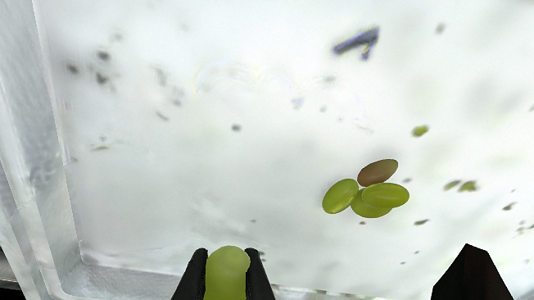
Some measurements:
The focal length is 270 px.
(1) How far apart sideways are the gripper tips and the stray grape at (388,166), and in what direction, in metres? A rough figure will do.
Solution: right: 0.10 metres
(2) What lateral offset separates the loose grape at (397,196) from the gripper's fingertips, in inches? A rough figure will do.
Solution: right: 4 inches
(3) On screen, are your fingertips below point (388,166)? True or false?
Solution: true
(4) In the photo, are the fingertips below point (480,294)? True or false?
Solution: false
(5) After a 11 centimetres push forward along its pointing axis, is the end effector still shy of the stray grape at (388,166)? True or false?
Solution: false
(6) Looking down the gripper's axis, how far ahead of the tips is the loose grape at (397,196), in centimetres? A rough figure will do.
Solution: about 5 centimetres
